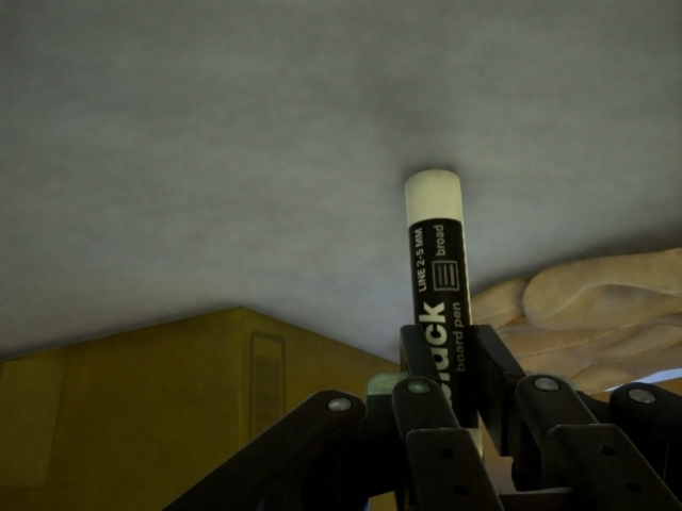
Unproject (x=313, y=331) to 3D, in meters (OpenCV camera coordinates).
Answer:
(-0.020, 0.055, 0.390)

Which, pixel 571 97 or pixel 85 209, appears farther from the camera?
pixel 85 209

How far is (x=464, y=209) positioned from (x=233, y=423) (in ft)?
0.571

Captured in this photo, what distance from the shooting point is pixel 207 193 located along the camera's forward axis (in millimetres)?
187

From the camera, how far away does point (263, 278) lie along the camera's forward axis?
274 mm

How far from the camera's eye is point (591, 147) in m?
0.170

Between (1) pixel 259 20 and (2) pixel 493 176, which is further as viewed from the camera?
(2) pixel 493 176

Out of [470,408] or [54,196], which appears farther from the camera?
[54,196]

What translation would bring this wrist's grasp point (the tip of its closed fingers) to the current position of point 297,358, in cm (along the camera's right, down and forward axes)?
(-6.1, 3.9, 19.3)

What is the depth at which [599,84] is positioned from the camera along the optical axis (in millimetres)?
141

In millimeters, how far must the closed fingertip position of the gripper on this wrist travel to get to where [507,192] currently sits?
69

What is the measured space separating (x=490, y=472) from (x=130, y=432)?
1740mm

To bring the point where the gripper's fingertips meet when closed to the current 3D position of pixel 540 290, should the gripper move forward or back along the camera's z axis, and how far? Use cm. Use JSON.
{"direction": "forward", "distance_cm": 10.8}

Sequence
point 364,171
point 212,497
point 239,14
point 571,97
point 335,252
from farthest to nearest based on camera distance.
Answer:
point 335,252 > point 364,171 > point 571,97 > point 239,14 > point 212,497

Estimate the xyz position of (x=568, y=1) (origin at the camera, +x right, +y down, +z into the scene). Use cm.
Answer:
(4.9, -5.4, 11.5)

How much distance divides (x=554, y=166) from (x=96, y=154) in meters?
0.147

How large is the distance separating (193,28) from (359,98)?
4.6 cm

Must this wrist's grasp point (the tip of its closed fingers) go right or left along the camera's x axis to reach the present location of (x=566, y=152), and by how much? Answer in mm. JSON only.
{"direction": "right", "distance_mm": 41}

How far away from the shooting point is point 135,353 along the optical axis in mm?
340

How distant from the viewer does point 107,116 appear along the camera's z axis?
0.473 ft

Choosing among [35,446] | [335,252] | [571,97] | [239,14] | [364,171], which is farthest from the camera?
[35,446]

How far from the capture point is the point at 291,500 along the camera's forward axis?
9.7 centimetres

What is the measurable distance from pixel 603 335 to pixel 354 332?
0.168 metres

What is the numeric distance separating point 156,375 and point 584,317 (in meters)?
0.250

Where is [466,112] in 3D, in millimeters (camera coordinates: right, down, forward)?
(35, -40, 150)

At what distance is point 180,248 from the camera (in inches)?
9.14

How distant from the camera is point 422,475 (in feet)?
0.283
